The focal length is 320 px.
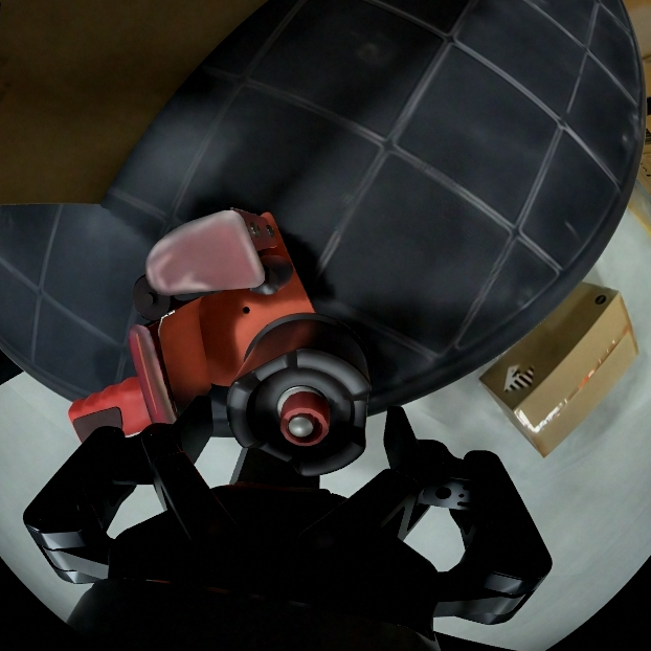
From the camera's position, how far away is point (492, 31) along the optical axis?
140mm

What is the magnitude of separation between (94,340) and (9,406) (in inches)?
67.29

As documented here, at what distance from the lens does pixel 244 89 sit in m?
0.159

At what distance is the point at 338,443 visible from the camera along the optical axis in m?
0.160

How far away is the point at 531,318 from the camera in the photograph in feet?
0.665

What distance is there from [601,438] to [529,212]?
160.4cm

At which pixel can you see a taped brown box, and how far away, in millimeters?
(590,324), 694 millimeters

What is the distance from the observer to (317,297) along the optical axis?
7.67 inches

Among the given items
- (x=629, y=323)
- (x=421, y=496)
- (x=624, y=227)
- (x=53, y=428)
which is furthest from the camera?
(x=53, y=428)

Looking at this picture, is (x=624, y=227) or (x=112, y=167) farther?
(x=624, y=227)

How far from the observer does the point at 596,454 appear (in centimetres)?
110.0

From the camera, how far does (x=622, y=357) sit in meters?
0.711

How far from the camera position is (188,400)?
169 millimetres

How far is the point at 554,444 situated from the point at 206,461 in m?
1.203

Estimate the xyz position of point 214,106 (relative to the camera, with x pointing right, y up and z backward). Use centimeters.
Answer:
(-7.0, 13.8, -16.1)

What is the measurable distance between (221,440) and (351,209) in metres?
1.043

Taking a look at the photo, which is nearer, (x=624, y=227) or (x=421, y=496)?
(x=421, y=496)

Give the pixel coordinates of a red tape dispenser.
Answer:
(324, 376)

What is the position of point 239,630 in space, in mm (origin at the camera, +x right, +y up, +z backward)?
(-10, -36, -25)
